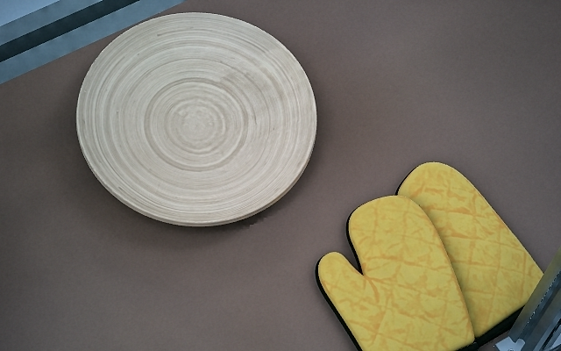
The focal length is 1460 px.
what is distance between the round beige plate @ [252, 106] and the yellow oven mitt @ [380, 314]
0.32 m

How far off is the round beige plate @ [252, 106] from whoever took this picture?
1.84 m

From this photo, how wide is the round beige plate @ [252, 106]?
0.30 m

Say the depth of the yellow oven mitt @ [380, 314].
1.72 m

